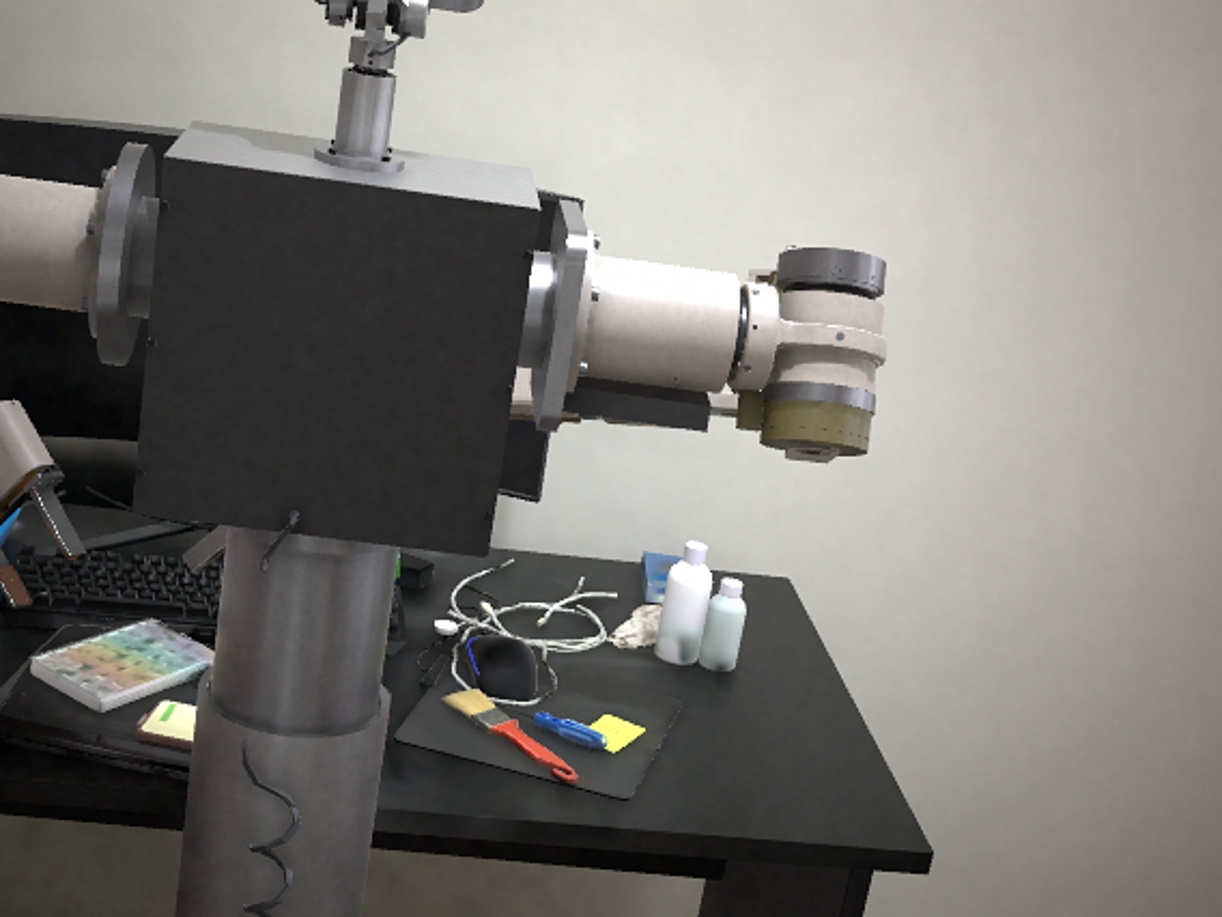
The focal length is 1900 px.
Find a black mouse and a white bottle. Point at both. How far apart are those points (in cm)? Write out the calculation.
Black mouse: at (508, 670), depth ≈ 203.1 cm
White bottle: at (678, 633), depth ≈ 218.3 cm
Difference across the image ≈ 19.5 cm
Depth difference = 218.3 - 203.1 = 15.2 cm
Straight-line distance = √(difference across the image² + depth difference²) = √(19.5² + 15.2²) = 24.7 cm
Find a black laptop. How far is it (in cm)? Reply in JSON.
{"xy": [13, 702], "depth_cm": 181.7}
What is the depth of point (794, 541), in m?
2.572
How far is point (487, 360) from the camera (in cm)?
138.7
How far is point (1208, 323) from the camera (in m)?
2.504
